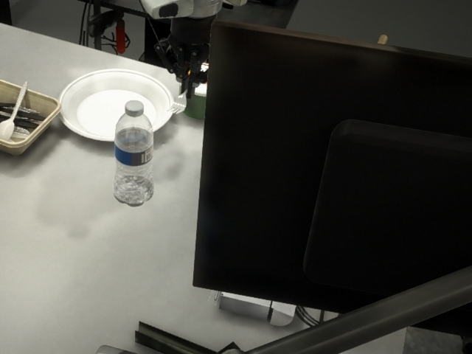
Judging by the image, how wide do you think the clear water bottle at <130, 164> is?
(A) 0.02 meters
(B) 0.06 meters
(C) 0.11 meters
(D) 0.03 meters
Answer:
(B) 0.06 meters
